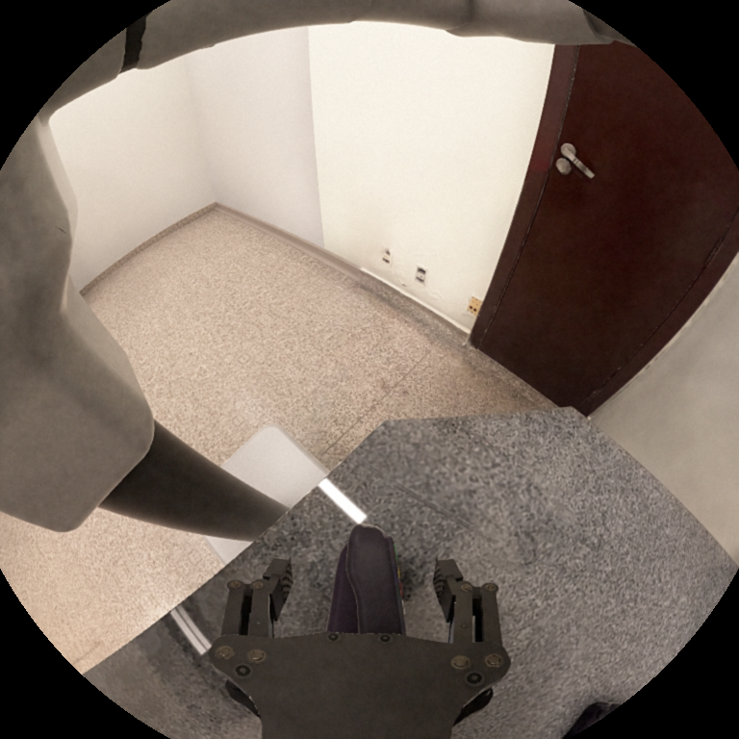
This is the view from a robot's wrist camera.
Input: Which one is more in the foreground, the surface at (573,413) or the glossy black block at (358,582)?
Output: The glossy black block at (358,582).
Input: Which one is more in the foreground, the surface at (312,277) or the surface at (369,512)?
Output: The surface at (369,512).
Input: Which one is more in the foreground, the surface at (542,291) or the surface at (412,482)?
Output: The surface at (412,482).
Input: Which one is more in the foreground, the surface at (399,632) or the surface at (460,438)?
Output: The surface at (399,632).
